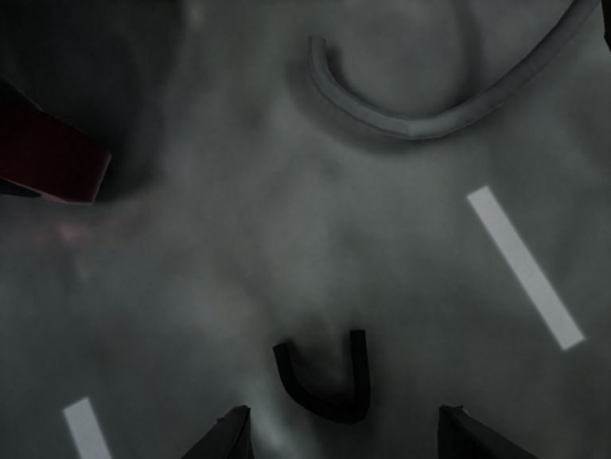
Measured in 3D, the distance from the spot at pixel <519, 148> to the grey curved cord near <550, 43> is 35 mm.
Along the camera's viewing axis, the black curved tube near <359, 350> is 118 mm out.
The distance from the camera to the spot at pixel <422, 63> is 142 mm.
Of the grey curved cord near <550, 43> and the spot at pixel <396, 61>, the more distant from the viewpoint is the spot at pixel <396, 61>.
The depth of the spot at pixel <423, 370> is 122 mm.
